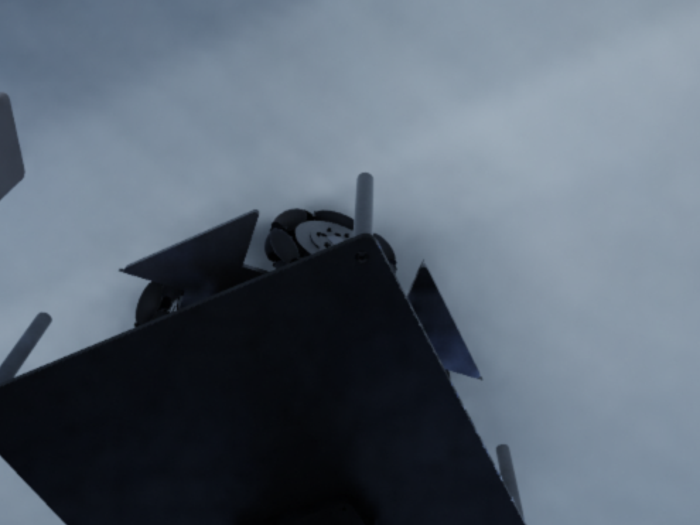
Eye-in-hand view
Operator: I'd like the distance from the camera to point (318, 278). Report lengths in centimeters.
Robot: Around 72.3 centimeters.
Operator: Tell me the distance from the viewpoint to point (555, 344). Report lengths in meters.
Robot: Depth: 1.148 meters.
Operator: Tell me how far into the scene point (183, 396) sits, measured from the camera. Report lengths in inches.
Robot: It's 31.6 inches away.
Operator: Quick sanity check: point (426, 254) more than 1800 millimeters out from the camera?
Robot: no
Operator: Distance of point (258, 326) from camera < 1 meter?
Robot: yes
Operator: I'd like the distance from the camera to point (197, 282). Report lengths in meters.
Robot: Its depth is about 0.946 meters.
